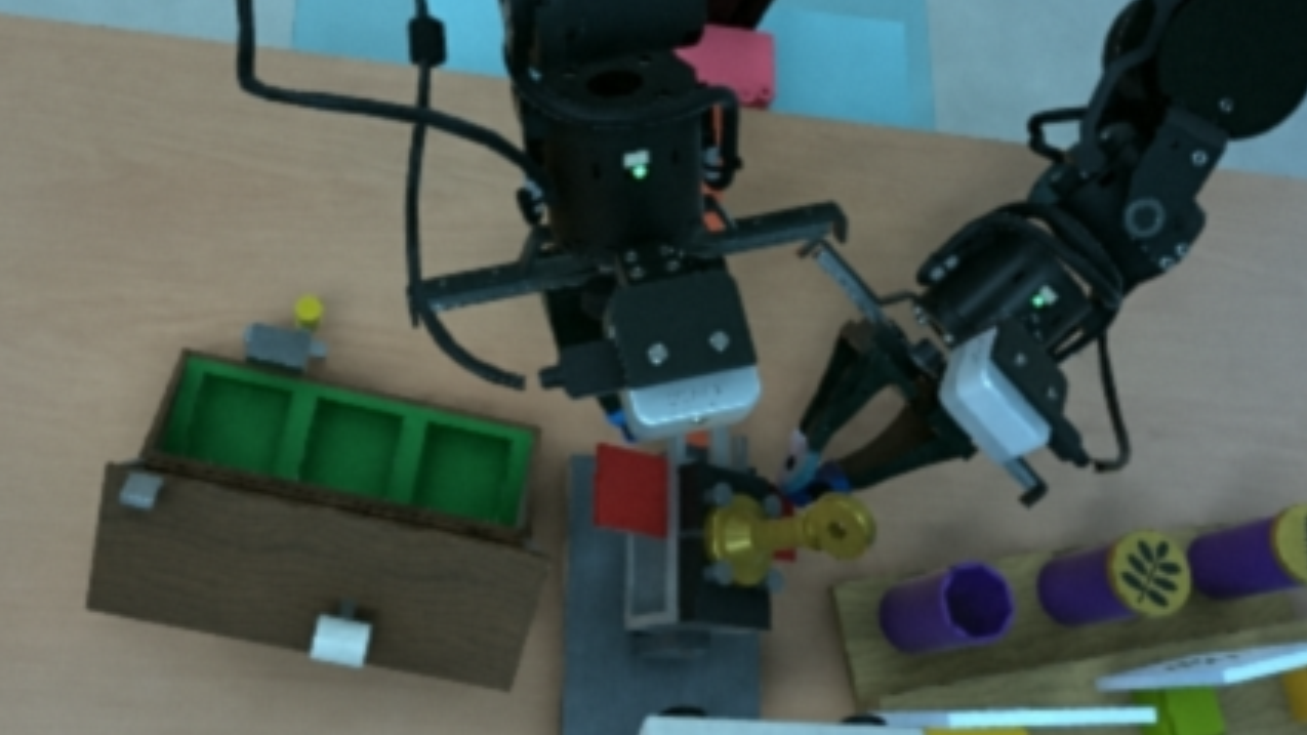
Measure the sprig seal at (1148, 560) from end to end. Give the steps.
Real size ≈ 4.1 cm
Endpoints: (1148, 529), (1148, 617)
Size in the image = 617 - 529 = 88 px
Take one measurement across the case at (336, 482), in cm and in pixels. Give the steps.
Real size ≈ 17.8 cm
Endpoints: (145, 441), (531, 524)
Size in the image = sqrt((531 - 145)^2 + (524 - 441)^2) = 395 px
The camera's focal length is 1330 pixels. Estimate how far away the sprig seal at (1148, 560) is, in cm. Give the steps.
Depth = focal length * real size / size in the image = 1330 * 4.1 / 88 = 62.0 cm
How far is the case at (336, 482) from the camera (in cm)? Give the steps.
Depth = focal length * real size / size in the image = 1330 * 17.8 / 395 = 59.9 cm
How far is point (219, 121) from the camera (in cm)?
69.6
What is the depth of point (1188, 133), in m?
0.575
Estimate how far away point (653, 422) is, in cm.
41.5
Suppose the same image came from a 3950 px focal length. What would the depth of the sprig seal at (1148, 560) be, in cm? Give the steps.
Depth = focal length * real size / size in the image = 3950 * 4.1 / 88 = 184.0 cm
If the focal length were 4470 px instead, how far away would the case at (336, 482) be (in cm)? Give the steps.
Depth = focal length * real size / size in the image = 4470 * 17.8 / 395 = 201.4 cm
